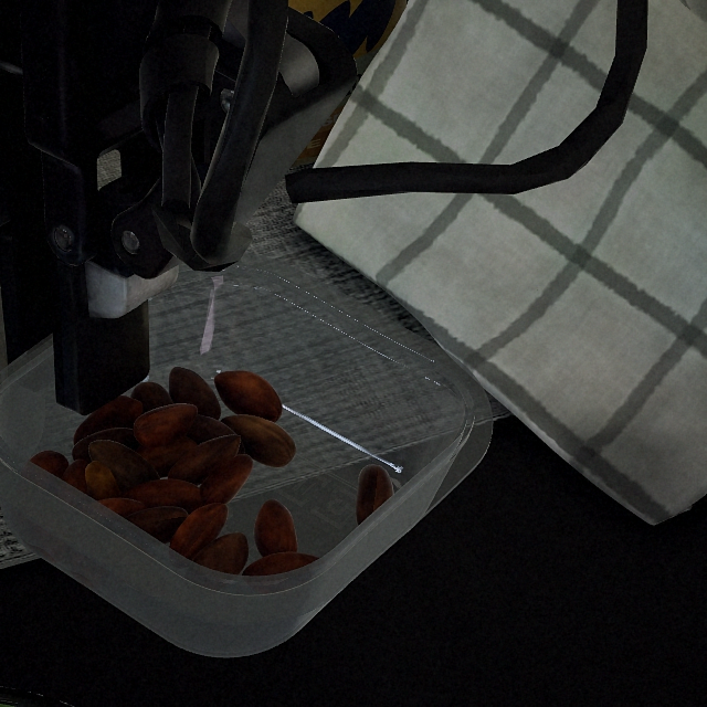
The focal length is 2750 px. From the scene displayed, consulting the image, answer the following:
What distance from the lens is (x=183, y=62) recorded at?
1.459 feet

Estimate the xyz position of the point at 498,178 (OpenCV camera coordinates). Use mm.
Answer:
(23, -28, 434)

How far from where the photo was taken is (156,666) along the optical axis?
24.14 inches

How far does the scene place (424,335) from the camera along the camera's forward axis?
69.3 centimetres

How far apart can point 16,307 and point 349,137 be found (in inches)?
6.65

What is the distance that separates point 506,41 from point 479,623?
0.155 meters

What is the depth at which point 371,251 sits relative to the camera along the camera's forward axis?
0.699 meters

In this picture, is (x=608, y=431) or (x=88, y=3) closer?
(x=88, y=3)

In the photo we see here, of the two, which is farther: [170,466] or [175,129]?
[170,466]

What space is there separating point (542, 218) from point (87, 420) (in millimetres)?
153

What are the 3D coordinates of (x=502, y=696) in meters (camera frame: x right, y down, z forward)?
(0.033, 0.076, 0.611)

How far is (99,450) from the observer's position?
1.884 feet

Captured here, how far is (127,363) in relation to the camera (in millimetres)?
573

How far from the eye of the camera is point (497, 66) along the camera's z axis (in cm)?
69.4

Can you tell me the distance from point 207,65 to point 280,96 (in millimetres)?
45

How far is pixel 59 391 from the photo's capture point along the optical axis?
568 mm

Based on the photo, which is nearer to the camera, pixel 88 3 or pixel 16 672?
pixel 88 3

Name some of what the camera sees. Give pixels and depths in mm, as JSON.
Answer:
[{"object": "almond", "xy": [157, 433], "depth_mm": 576}]
